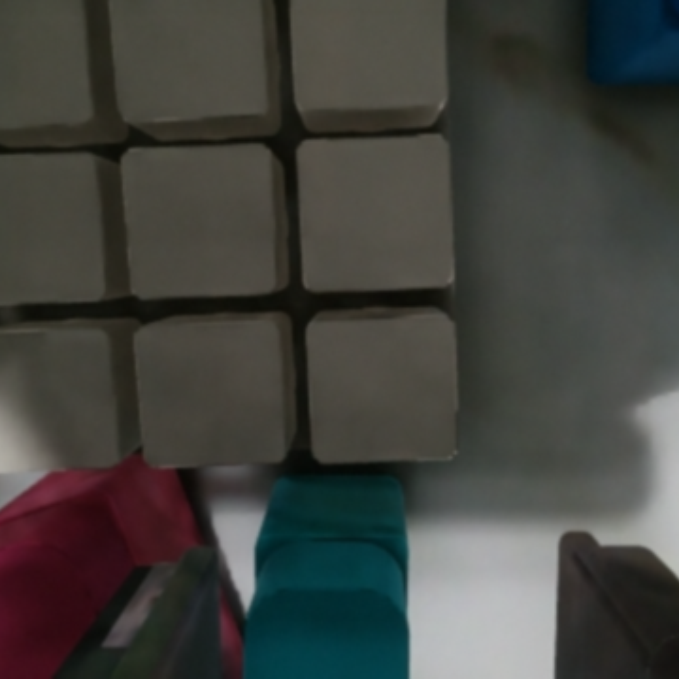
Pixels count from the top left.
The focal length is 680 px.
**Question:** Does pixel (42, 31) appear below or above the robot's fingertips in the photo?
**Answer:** above

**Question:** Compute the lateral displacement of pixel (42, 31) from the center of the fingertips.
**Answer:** left by 6.0 centimeters

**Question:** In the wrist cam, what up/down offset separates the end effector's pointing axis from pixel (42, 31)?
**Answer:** up by 8.6 centimeters

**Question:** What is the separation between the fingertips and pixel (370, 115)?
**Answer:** 8.8 centimeters

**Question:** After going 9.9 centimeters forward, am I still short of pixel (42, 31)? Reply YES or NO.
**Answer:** NO

